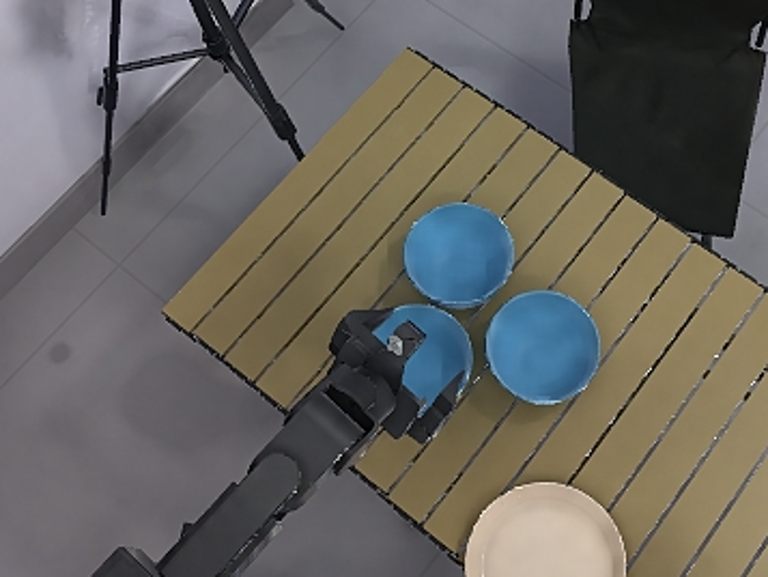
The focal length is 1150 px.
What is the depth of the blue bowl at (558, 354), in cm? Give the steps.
Real size: about 14.0 cm
Edge pixels: (484, 347), (599, 347)
Size in pixels = 599 - 484 = 115 px
Distance from the camera = focal length * real size / size in pixels = 1150 * 14.0 / 115 = 140.0 cm
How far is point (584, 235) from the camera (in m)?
1.51
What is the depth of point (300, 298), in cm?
149.4
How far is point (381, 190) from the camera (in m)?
1.55
